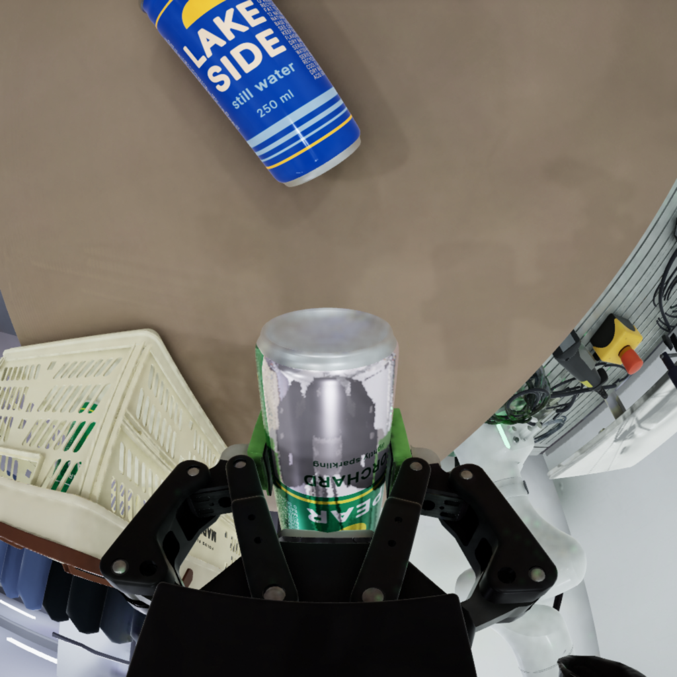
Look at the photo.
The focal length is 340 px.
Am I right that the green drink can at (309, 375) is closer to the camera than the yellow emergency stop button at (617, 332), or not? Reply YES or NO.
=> YES
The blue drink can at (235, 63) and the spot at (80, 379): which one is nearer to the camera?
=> blue drink can at (235, 63)
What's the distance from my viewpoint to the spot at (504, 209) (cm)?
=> 21.5
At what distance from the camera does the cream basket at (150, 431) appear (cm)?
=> 38.1
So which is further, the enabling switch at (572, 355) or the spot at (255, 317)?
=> enabling switch at (572, 355)
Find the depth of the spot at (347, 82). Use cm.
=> 15.5
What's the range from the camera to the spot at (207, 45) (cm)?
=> 9.8
